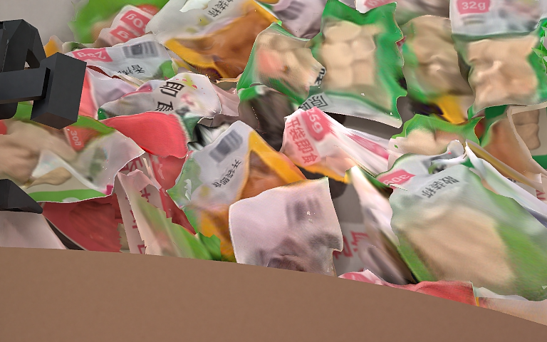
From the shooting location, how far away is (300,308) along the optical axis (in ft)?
1.952

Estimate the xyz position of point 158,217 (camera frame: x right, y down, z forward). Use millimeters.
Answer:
(-82, 33, 1226)

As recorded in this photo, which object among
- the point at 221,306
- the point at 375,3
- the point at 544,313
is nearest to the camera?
the point at 221,306

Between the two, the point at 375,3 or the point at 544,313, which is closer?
the point at 544,313

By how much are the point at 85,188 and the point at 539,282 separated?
13.16 inches

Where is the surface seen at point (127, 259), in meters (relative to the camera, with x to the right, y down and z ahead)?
(-0.051, 0.031, 0.598)

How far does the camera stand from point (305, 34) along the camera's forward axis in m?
1.358

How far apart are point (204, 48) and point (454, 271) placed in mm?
298

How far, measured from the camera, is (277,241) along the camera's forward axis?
119.7cm

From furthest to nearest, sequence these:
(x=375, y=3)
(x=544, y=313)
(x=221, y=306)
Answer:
(x=375, y=3)
(x=544, y=313)
(x=221, y=306)

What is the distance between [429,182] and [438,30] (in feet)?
0.482

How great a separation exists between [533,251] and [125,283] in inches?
24.69

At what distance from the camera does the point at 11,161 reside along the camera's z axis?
1250 mm

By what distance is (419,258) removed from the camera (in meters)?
1.190

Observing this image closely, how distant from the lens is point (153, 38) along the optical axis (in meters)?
1.353

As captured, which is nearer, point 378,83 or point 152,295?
point 152,295

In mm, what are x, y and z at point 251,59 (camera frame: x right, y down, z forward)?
(-17, -84, 1288)

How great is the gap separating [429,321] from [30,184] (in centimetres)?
69.3

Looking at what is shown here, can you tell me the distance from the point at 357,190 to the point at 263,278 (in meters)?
0.613

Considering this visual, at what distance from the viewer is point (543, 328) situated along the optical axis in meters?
0.596

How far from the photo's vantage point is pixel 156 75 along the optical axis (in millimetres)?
1336

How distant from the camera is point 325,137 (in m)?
1.230

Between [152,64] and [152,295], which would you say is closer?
[152,295]
